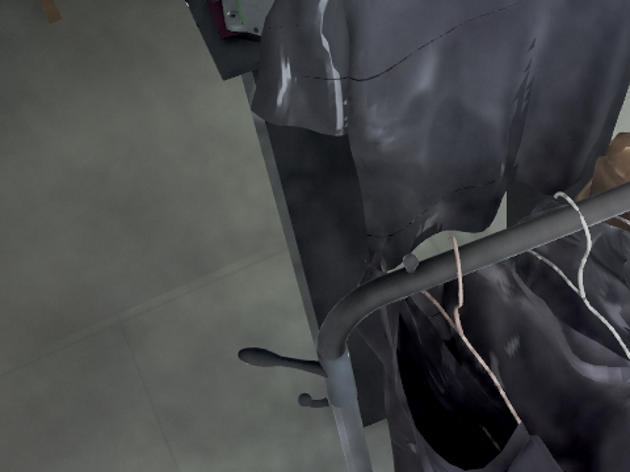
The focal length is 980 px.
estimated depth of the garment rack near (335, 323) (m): 0.8
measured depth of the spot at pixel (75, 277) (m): 2.6
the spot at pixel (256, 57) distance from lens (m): 1.3
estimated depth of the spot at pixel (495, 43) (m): 1.1
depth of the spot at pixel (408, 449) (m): 1.3
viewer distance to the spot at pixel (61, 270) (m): 2.6
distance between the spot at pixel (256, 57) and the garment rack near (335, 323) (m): 0.6
